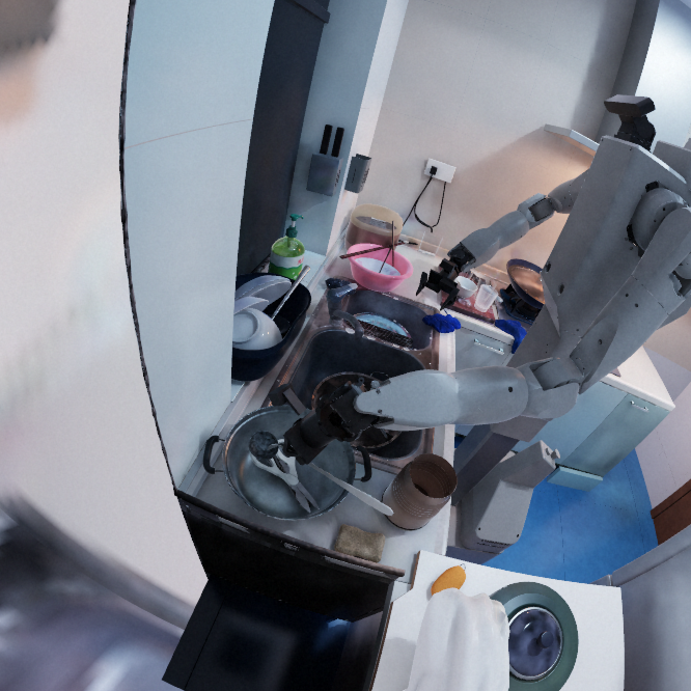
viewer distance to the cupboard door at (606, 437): 1.6 m.
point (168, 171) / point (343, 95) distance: 1.0 m.
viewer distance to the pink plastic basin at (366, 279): 1.4 m.
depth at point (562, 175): 1.5 m.
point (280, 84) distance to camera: 0.8 m.
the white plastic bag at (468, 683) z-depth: 0.3 m.
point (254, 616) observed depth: 1.1 m.
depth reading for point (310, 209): 1.3 m.
